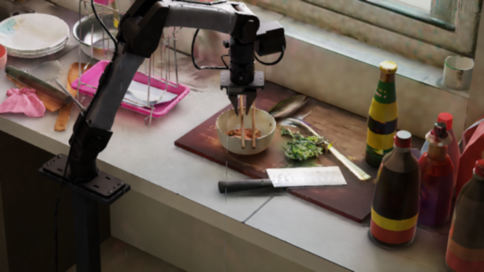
**Question:** Give me the width of the sauce bottle at (385, 227), please. In feet, please.
**Answer:** 0.3

